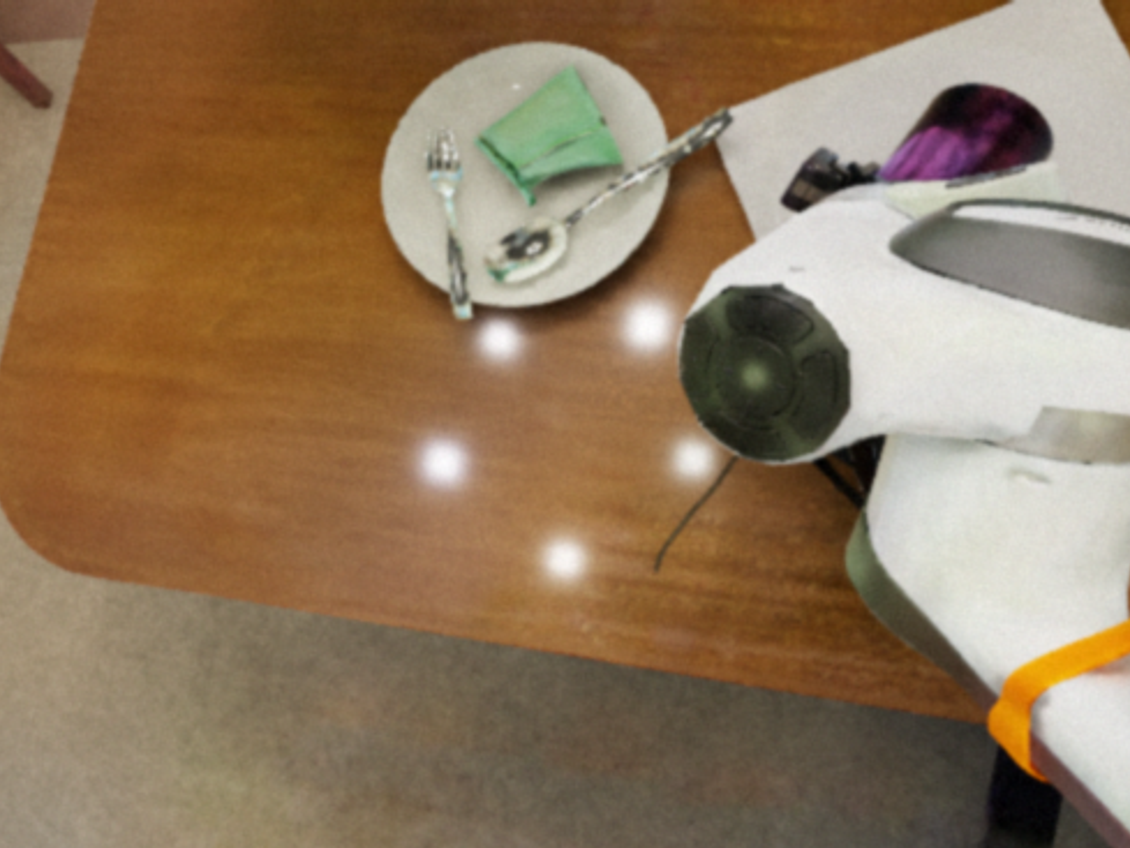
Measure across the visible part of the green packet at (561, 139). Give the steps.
Actual size ~ 8.7 cm
Opposite edges: (510, 178), (600, 111)
Size in the image = sqrt((600 - 510)**2 + (178 - 111)**2) = 112 px
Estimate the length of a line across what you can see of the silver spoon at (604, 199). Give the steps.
Actual size ~ 20.7 cm
Opposite edges: (489, 276), (732, 114)
Size in the image = sqrt((732 - 489)**2 + (276 - 114)**2) = 292 px
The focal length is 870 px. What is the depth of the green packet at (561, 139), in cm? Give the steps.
Distance from the camera = focal length * actual size / size in the image = 870 * 8.7 / 112 = 67.6 cm
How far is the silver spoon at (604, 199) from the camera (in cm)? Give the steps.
Distance from the camera = focal length * actual size / size in the image = 870 * 20.7 / 292 = 61.7 cm
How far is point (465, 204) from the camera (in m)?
0.691
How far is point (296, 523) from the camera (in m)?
0.670
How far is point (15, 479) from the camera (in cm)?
73.0
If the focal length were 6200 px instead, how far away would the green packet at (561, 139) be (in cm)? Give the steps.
Distance from the camera = focal length * actual size / size in the image = 6200 * 8.7 / 112 = 481.6 cm
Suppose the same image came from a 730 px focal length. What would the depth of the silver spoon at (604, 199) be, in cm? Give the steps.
Distance from the camera = focal length * actual size / size in the image = 730 * 20.7 / 292 = 51.8 cm
